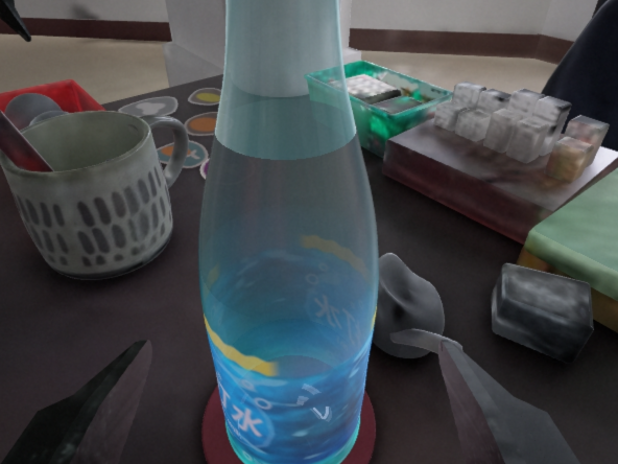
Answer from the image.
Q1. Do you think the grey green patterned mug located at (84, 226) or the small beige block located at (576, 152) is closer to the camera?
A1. the grey green patterned mug

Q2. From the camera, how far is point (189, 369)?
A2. 0.258 m

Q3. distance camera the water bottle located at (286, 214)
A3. 0.116 m

